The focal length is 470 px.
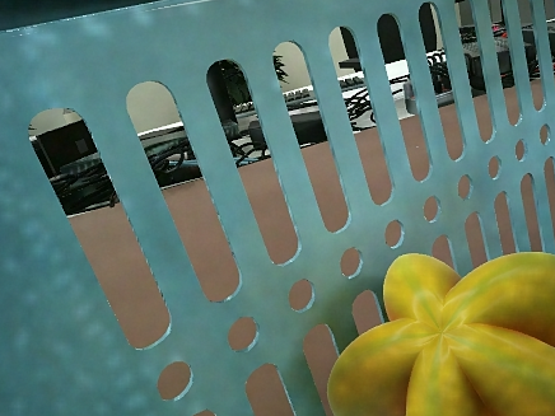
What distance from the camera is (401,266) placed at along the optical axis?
0.102 m

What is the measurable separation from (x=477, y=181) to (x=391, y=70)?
112.9 centimetres

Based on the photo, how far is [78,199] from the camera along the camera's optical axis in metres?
0.712

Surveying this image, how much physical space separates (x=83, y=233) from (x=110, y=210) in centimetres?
6.8

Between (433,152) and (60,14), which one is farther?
(433,152)

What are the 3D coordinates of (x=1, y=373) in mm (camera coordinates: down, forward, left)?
(26, 79, 44)

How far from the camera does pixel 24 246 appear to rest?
8.9 cm

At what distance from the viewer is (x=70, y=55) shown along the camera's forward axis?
0.095 meters

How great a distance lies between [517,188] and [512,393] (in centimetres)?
12.5

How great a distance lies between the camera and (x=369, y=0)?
0.437 feet

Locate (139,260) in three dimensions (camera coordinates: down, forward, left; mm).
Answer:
(47, 438, 124)

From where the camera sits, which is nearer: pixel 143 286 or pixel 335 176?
pixel 143 286

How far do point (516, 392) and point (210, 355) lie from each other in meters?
0.069

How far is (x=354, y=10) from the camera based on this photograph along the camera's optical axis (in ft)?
0.428

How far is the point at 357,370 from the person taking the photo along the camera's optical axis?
0.313 ft

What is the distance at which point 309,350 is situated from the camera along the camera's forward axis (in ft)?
0.819

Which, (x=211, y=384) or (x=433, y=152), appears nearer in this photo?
(x=211, y=384)
